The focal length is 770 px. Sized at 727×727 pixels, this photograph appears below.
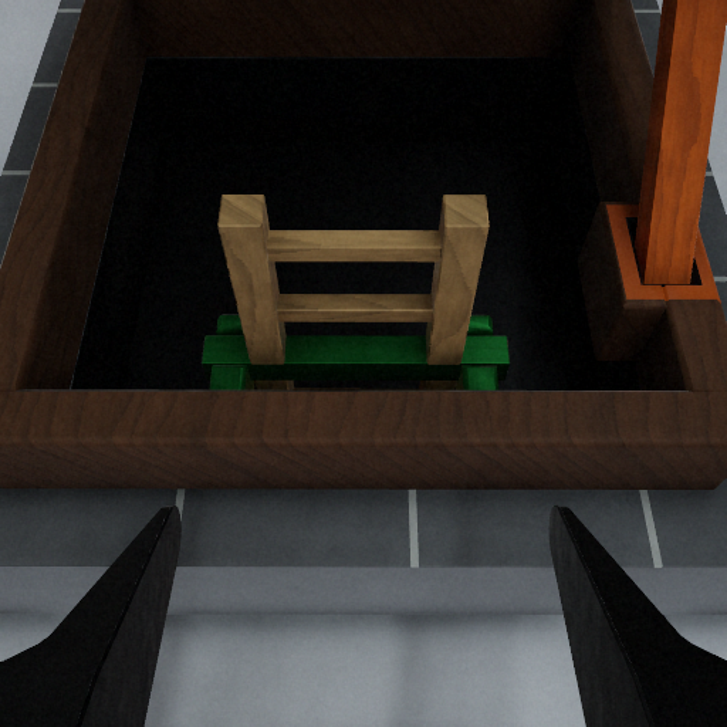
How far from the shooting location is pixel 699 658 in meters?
0.078

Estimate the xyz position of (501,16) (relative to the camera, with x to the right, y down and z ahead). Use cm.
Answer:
(4.0, -10.0, 22.2)

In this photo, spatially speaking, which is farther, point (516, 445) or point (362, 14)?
point (362, 14)

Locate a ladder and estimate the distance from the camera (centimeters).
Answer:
(358, 354), 15.8 centimeters

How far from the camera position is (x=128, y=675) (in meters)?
0.086

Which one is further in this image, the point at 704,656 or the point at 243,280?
the point at 243,280

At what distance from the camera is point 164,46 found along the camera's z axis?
0.757ft

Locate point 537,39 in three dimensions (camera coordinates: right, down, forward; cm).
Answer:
(5.1, -9.6, 22.8)

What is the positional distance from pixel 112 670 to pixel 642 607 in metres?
0.058

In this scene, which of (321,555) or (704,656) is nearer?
(704,656)

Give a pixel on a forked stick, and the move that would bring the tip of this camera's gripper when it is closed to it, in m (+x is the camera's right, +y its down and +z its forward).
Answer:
(663, 213), offset (0.061, -0.051, 0.048)

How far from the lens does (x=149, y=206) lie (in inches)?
9.33

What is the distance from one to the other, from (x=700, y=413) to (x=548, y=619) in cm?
6.9

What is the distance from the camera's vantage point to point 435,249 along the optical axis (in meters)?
0.129

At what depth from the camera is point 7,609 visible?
7.15 inches

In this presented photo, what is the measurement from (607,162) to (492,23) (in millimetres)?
60

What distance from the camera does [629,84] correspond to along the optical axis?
19.4 cm

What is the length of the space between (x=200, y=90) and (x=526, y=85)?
10.3cm

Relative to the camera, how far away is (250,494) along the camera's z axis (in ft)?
0.524
